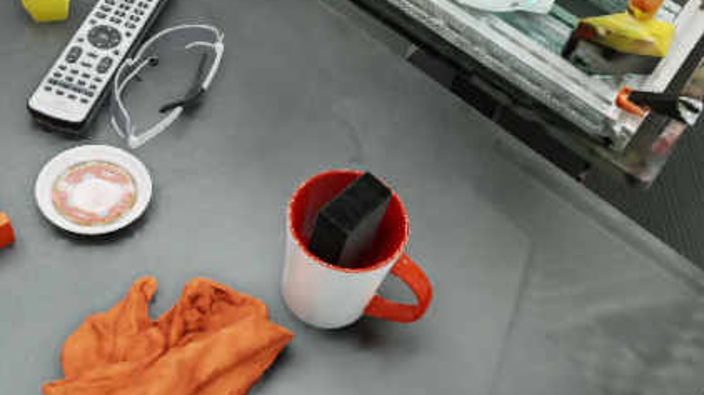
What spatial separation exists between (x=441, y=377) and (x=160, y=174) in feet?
0.97

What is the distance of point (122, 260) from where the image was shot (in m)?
0.69

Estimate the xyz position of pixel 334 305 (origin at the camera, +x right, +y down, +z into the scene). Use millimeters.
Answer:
(-13, 83, 649)

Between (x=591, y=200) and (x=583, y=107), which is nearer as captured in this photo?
(x=591, y=200)

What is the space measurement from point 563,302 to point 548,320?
2.6 cm

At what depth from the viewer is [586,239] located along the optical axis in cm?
78.8

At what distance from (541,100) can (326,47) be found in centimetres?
24.6

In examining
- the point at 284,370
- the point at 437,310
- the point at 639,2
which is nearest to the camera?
the point at 284,370

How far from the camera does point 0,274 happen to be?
2.202 feet

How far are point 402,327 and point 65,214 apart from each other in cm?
28.6

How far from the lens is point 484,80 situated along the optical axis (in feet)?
3.06

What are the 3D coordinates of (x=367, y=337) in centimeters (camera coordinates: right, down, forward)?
(1.4, 11.5, 69.2)

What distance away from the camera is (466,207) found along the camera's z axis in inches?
30.87

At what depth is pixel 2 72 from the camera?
77.7 centimetres

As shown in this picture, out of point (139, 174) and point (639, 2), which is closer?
point (139, 174)

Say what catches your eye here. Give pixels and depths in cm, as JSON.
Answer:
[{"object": "orange cloth", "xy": [119, 367], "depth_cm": 61.8}, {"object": "clear safety glasses", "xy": [155, 49], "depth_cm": 81.3}, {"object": "black eraser", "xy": [346, 244], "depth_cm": 59.7}, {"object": "small dish", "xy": [75, 199], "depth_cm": 71.3}, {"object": "remote control", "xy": [59, 97], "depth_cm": 74.7}]

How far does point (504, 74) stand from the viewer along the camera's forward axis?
0.93m

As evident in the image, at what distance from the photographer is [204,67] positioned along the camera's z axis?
32.38 inches
